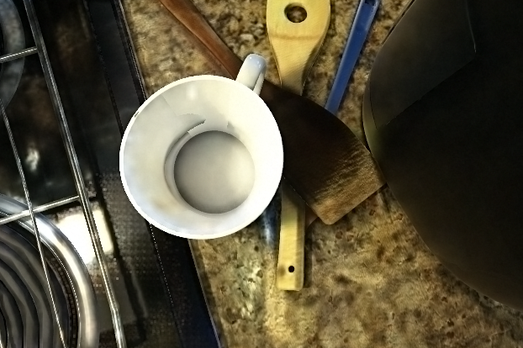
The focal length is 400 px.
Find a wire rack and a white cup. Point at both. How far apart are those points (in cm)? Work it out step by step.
Wire rack: pixel (40, 50), depth ≈ 31.6 cm
White cup: pixel (215, 150), depth ≈ 31.4 cm
Difference in the image plane ≈ 16.2 cm
Depth difference = 31.6 - 31.4 = 0.2 cm
Total distance = sqrt(difference in the image plane^2 + depth difference^2) = sqrt(16.2^2 + 0.2^2) = 16.2 cm
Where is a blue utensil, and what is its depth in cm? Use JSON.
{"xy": [346, 61], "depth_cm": 37.3}
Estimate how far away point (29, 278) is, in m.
0.30
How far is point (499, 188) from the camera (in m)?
0.21
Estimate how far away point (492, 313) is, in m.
0.36
